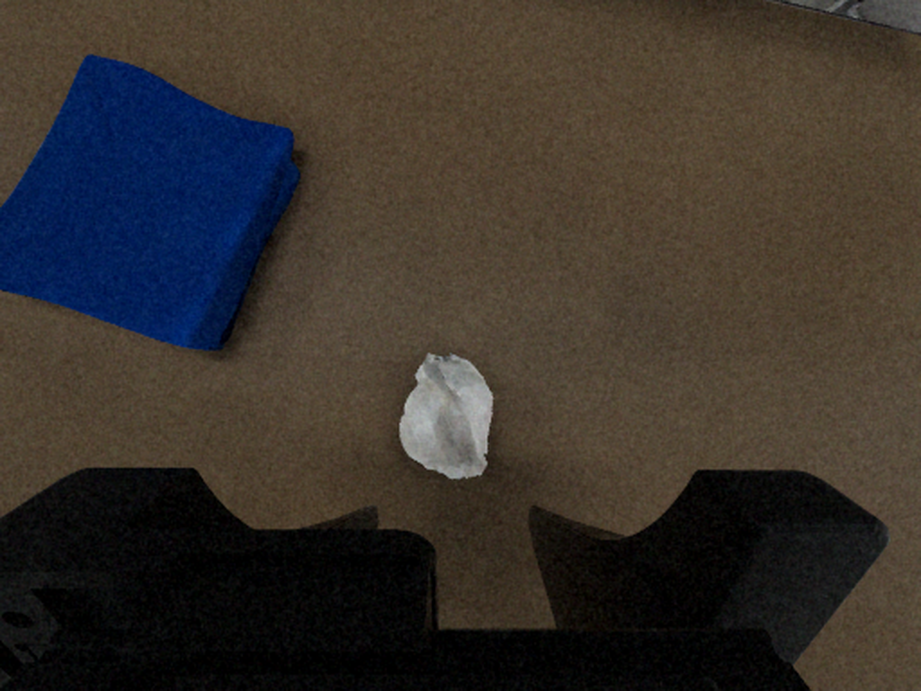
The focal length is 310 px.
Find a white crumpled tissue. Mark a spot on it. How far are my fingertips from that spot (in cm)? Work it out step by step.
Where the fingertips would meet: at (453, 513), depth ≈ 14.8 cm
White crumpled tissue: at (430, 421), depth ≈ 20.7 cm
Forward = object depth − fingertip depth = 20.7 − 14.8 = 5.9 cm
Right of the fingertips ≈ -1.7 cm
Down from the fingertips ≈ -2.9 cm
Straight-line distance = √(forward² + right² + down²) = √(5.9² + (-1.7)² + (-2.9)²) = 6.8 cm
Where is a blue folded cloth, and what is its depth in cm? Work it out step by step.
Location: (103, 198)
Opposite edges: (99, 318), (190, 95)
Size in the image = √((190 − 99)² + (318 − 95)²) = 241 px
True size ≈ 18.0 cm
Distance = focal length × true size ÷ size in the image = 310 × 18.0 ÷ 241 = 23.2 cm
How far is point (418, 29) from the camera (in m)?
0.279
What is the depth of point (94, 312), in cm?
21.1
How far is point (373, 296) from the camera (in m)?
0.245
